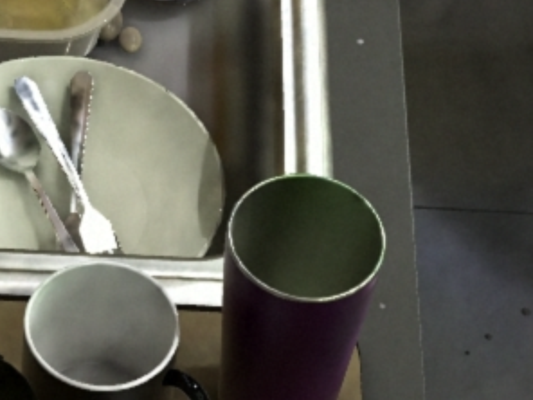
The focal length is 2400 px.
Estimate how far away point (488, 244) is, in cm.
252.4
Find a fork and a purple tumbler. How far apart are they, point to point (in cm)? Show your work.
Fork: at (98, 226), depth: about 157.7 cm
Purple tumbler: at (292, 265), depth: about 131.9 cm
Gap across the image: about 10.4 cm
Depth gap = 157.7 - 131.9 = 25.8 cm
Straight-line distance = sqrt(gap across the image^2 + depth gap^2) = sqrt(10.4^2 + 25.8^2) = 27.8 cm
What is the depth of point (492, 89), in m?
2.666
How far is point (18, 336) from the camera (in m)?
1.384
